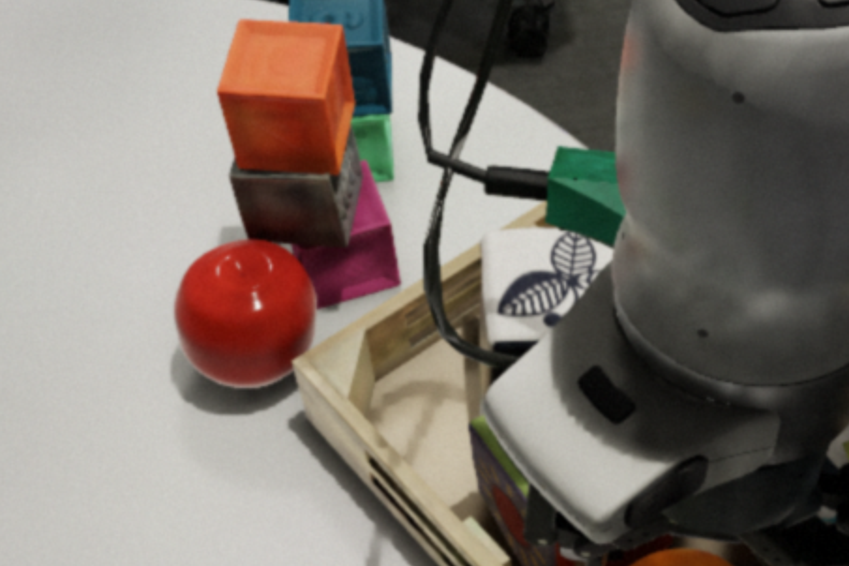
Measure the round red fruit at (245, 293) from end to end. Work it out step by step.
True size ≈ 8.0 cm
Edge pixels: (245, 239), (245, 387)
Size in pixels = 387 - 239 = 148 px
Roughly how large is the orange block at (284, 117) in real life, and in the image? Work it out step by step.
True size ≈ 7.4 cm
Edge pixels: (281, 170), (290, 22)
Size in pixels = √((290 - 281)² + (170 - 22)²) = 148 px
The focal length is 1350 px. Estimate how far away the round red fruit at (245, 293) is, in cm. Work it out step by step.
Distance from the camera = focal length × true size / size in pixels = 1350 × 8.0 / 148 = 73.0 cm
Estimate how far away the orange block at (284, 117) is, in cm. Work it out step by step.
Distance from the camera = focal length × true size / size in pixels = 1350 × 7.4 / 148 = 67.5 cm
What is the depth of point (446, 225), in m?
0.82
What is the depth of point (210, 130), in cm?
87.3
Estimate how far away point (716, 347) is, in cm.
39.1
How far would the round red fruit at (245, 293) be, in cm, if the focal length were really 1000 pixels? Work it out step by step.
Distance from the camera = focal length × true size / size in pixels = 1000 × 8.0 / 148 = 54.1 cm
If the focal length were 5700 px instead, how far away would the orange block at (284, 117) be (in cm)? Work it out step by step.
Distance from the camera = focal length × true size / size in pixels = 5700 × 7.4 / 148 = 285.0 cm
